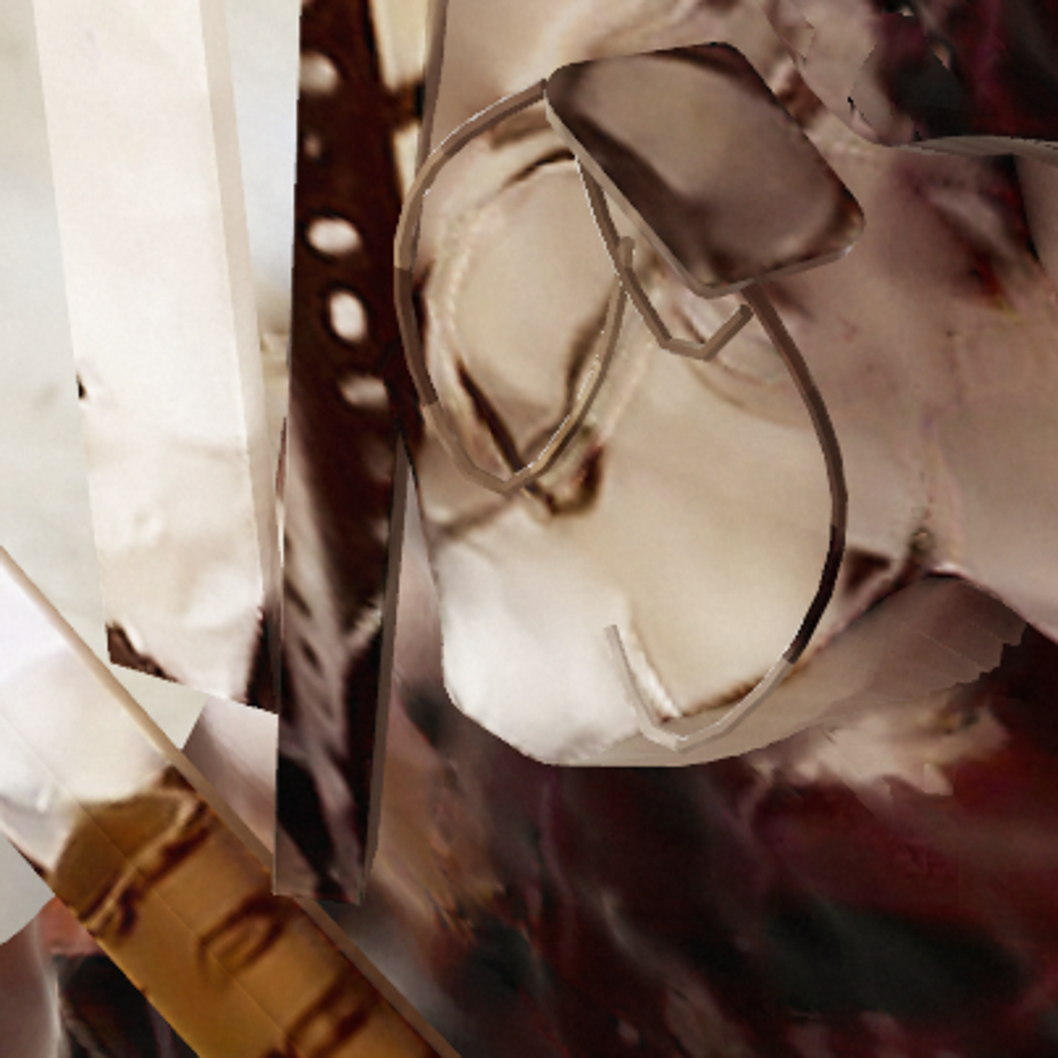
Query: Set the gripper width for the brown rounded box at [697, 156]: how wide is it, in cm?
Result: Probably around 4.2 centimetres.
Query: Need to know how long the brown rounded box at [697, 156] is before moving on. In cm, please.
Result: 6.1 centimetres.
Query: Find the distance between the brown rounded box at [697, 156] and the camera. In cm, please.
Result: Close to 41.4 centimetres.
